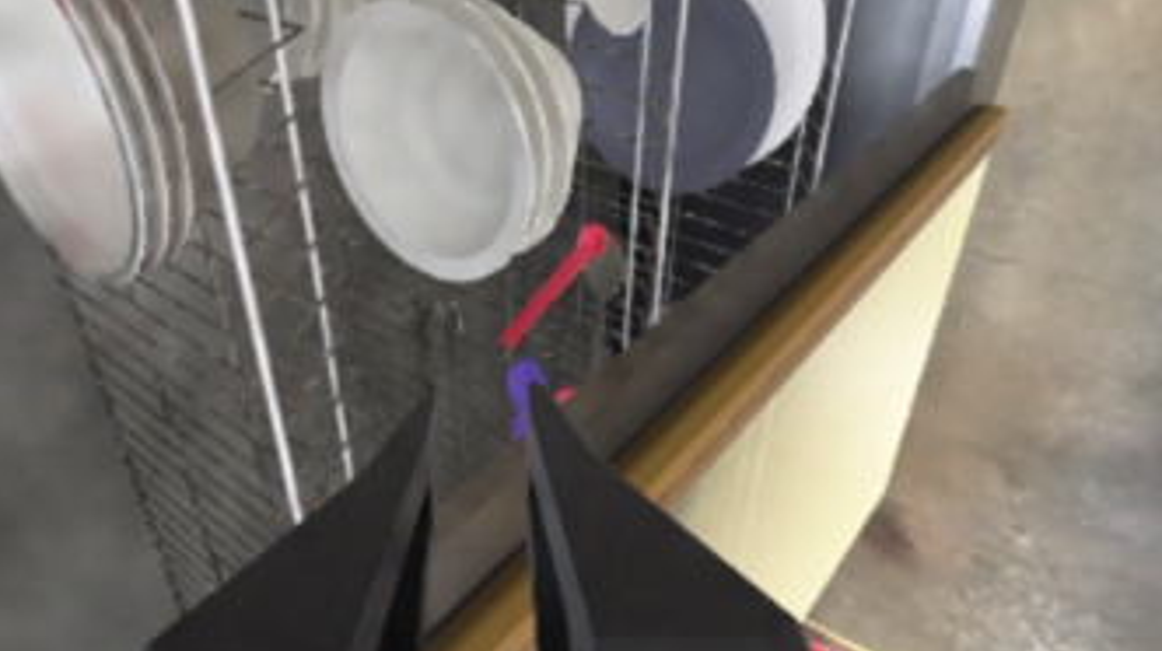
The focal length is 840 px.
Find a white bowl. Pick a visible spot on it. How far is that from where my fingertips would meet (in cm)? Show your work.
Where the fingertips would meet: pixel (480, 418), depth: about 15.1 cm
White bowl: pixel (386, 127), depth: about 57.3 cm
Ahead = object depth - fingertip depth = 57.3 - 15.1 = 42.2 cm
Right of the fingertips: about -7.0 cm
Down from the fingertips: about -13.8 cm
Distance = sqrt(ahead^2 + right^2 + down^2) = sqrt(42.2^2 + (-7.0)^2 + (-13.8)^2) = 44.9 cm
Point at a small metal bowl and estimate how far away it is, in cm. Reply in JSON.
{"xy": [50, 40], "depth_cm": 35.7}
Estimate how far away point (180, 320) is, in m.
0.72
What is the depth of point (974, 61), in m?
0.86
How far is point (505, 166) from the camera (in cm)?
54.9
